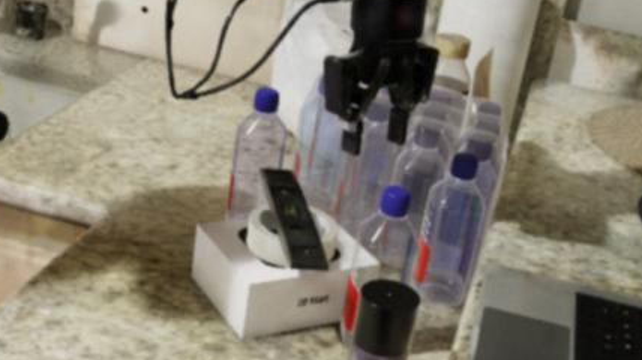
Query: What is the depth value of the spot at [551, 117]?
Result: 1.53 m
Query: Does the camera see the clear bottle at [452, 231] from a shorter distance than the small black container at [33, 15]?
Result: yes
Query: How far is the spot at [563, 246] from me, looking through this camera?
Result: 1.14 m
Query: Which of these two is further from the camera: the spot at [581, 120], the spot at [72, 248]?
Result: the spot at [581, 120]
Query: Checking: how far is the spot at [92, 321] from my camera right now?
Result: 1.09 m
